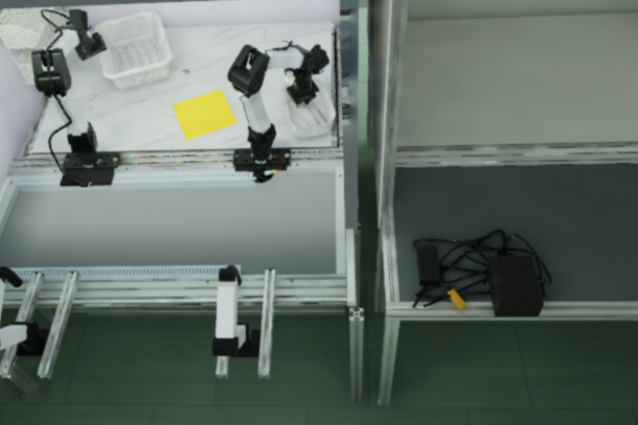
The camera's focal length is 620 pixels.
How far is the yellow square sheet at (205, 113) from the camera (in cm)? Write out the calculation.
Actual size ≈ 19.6 cm
Opposite edges: (179, 123), (228, 105)
Size in the image = √((228 − 179)² + (123 − 105)²) = 52 px
Depth = focal length × actual size / size in the image = 620 × 19.6 / 52 = 233.7 cm
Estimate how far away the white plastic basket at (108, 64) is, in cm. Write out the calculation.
Actual size ≈ 26.6 cm
Opposite edges: (100, 58), (167, 41)
Size in the image = √((167 − 100)² + (58 − 41)²) = 69 px
Depth = focal length × actual size / size in the image = 620 × 26.6 / 69 = 239.0 cm
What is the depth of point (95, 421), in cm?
239.2
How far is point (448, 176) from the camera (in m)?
2.066
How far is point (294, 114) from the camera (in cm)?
229.7
